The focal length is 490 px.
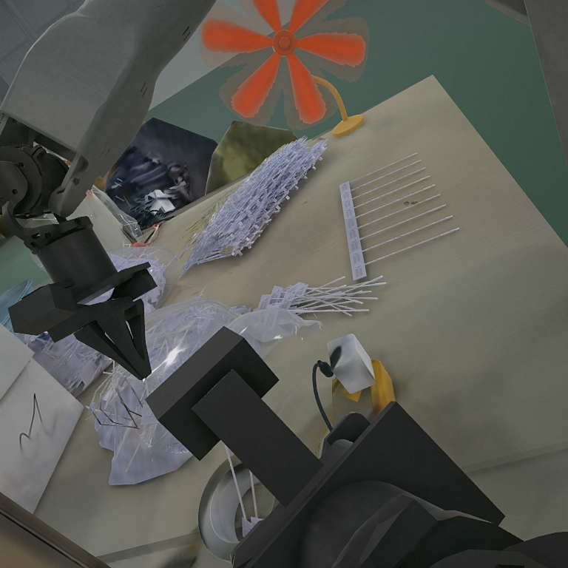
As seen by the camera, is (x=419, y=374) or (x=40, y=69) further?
(x=419, y=374)

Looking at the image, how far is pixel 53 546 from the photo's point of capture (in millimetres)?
450

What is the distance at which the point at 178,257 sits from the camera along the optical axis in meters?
1.206

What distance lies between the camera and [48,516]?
0.681m

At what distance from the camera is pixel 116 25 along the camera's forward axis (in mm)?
455

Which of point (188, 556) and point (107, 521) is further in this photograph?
point (107, 521)

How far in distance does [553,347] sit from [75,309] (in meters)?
0.439

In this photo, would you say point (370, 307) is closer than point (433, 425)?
No

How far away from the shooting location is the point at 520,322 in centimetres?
51.5

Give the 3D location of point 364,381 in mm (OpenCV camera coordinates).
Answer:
(81, 99, 495)

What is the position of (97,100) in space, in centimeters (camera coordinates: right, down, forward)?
(-16.9, -16.7, 44.2)

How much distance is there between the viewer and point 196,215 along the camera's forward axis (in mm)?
1390

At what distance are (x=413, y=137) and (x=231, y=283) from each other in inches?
19.14

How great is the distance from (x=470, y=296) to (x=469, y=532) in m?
0.485

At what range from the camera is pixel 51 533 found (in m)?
0.453

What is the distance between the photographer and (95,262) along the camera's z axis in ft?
1.519

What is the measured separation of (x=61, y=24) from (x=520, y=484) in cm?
57.1
